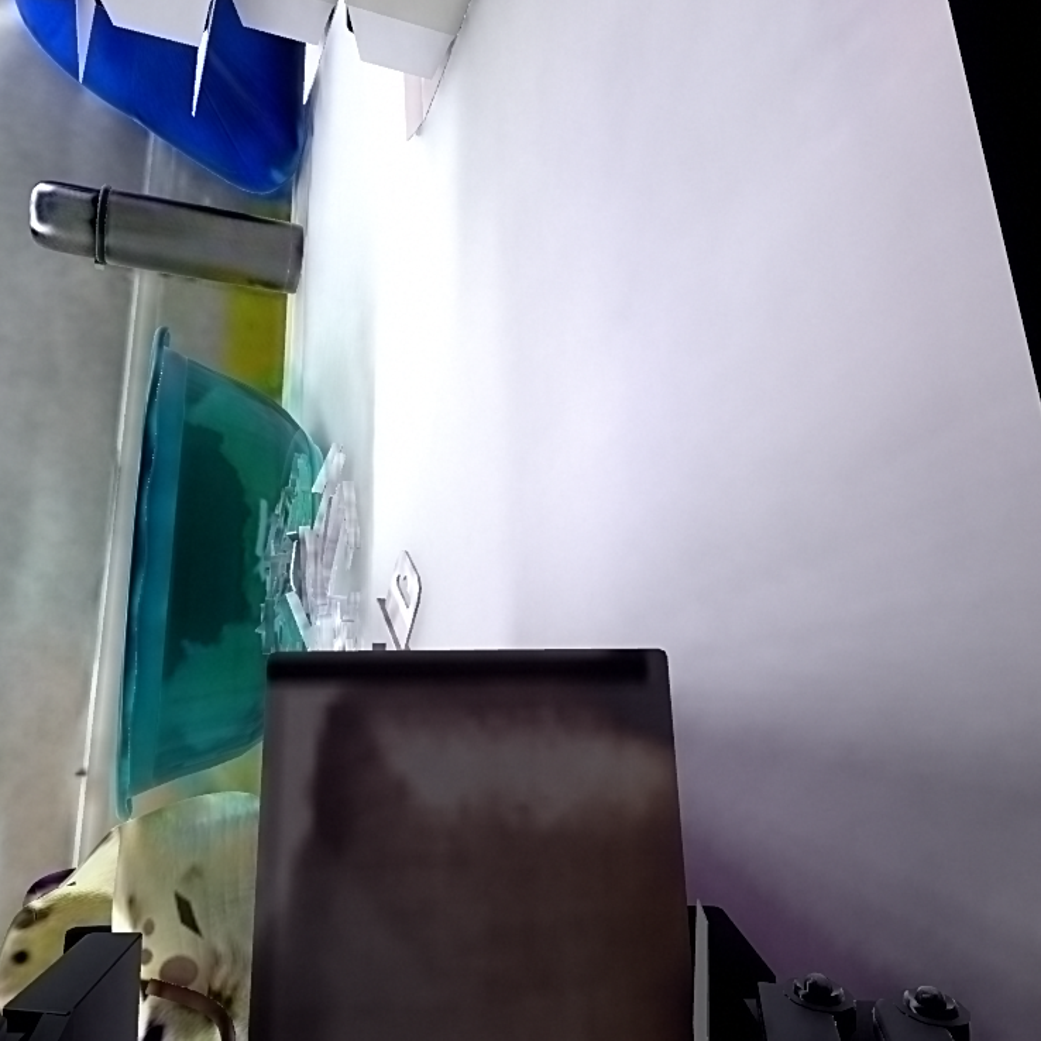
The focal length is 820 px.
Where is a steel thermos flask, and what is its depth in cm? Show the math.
Pixel: (212, 253)
Edges: (194, 277), (204, 206)
Apparent span = sqrt((204 - 194)**2 + (277 - 206)**2) = 72 px
Real span ~ 6.6 cm
Distance from the camera = focal length * real span / apparent span = 820 * 6.6 / 72 = 75.2 cm
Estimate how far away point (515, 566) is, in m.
0.251
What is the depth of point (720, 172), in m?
0.168
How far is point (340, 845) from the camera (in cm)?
9.4
